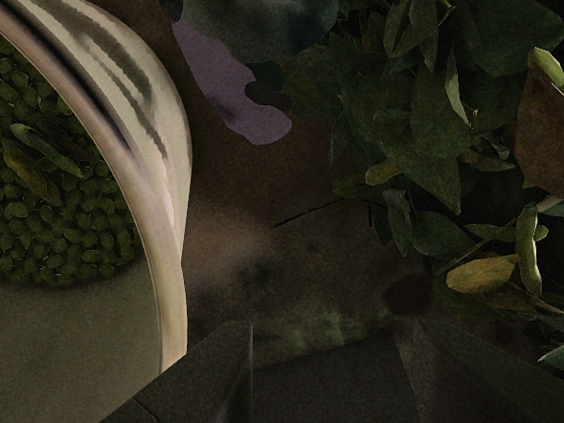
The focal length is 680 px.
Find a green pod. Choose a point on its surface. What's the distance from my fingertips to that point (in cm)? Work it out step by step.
Where the fingertips would meet: at (331, 351), depth ≈ 11.2 cm
Green pod: at (43, 123), depth ≈ 42.4 cm
Ahead = object depth − fingertip depth = 42.4 − 11.2 = 31.2 cm
Right of the fingertips ≈ -14.5 cm
Down from the fingertips ≈ -10.1 cm
Total distance = √(ahead² + right² + down²) = √(31.2² + (-14.5)² + (-10.1)²) = 35.9 cm
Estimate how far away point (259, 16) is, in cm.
24.0
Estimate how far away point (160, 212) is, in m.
0.199
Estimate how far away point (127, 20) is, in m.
0.429
